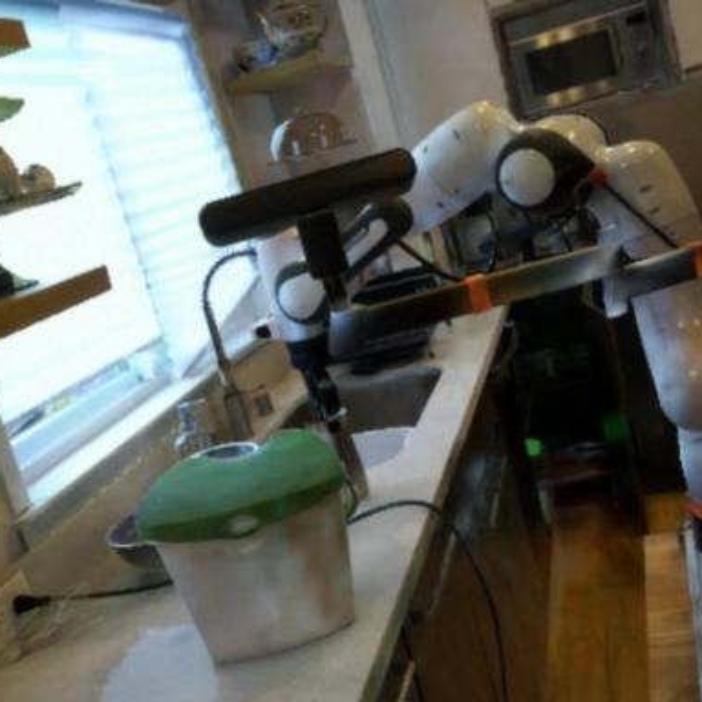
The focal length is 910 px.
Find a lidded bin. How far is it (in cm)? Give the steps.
Location: (227, 558)
Endpoints: (230, 457), (287, 650)
Size in pixels = sqrt((287 - 230)^2 + (650 - 457)^2) = 201 px
Real size ≈ 26.3 cm
Distance from the camera = focal length * real size / size in pixels = 910 * 26.3 / 201 = 119.1 cm
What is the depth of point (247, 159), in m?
2.818
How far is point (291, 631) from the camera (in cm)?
116.6
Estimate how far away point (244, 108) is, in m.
2.876
